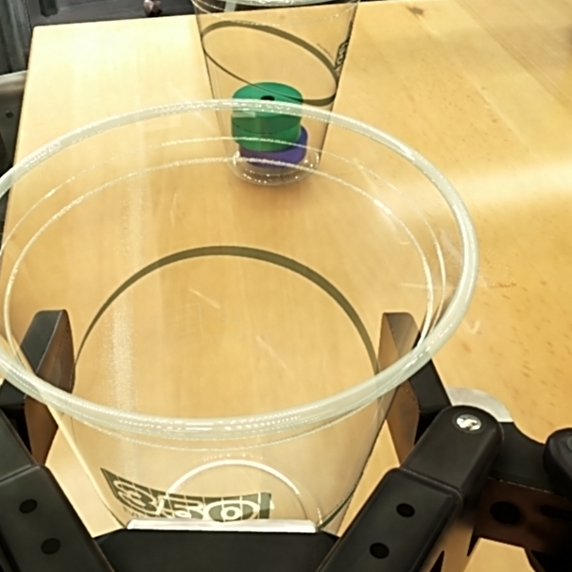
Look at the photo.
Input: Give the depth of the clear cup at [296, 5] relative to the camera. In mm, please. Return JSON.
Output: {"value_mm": 303}
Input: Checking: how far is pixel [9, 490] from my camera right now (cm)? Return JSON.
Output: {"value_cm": 11.3}
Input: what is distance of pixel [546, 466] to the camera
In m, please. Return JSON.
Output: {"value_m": 0.134}
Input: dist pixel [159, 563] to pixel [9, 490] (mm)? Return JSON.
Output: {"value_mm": 25}
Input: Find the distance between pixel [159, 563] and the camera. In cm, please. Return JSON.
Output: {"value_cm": 11.1}
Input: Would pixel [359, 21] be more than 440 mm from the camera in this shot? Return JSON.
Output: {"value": true}
